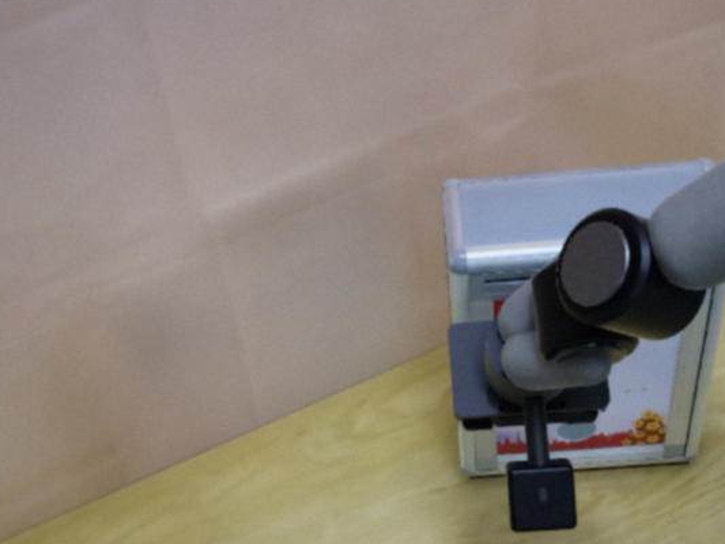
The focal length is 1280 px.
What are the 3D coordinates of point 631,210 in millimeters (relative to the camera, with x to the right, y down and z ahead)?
(186, -43, 884)

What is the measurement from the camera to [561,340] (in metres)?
0.726

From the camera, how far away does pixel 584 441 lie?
1034 millimetres

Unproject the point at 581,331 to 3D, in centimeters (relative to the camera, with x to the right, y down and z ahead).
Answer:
(12.3, 3.3, 72.0)

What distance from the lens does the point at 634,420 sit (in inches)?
39.94

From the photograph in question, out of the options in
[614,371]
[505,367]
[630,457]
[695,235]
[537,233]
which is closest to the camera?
[695,235]

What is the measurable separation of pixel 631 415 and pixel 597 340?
30.5cm

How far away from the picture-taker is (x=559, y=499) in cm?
80.2

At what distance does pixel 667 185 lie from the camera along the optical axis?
896mm

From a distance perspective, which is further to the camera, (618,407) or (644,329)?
(618,407)

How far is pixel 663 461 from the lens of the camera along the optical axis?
1.054 meters

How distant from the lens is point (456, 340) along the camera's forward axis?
0.855m

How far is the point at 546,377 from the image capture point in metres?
0.759

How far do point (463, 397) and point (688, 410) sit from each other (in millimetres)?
249

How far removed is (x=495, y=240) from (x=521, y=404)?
11.7cm

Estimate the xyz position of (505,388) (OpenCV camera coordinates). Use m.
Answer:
(0.091, 0.074, 0.816)

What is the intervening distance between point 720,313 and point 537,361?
217mm

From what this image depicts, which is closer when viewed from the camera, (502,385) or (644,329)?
(644,329)

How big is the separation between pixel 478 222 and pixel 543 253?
0.174ft

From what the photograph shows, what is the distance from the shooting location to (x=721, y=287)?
0.892 m

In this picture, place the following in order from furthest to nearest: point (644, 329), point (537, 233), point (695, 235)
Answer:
point (537, 233), point (644, 329), point (695, 235)

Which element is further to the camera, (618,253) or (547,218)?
(547,218)

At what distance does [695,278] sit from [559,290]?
0.255 ft
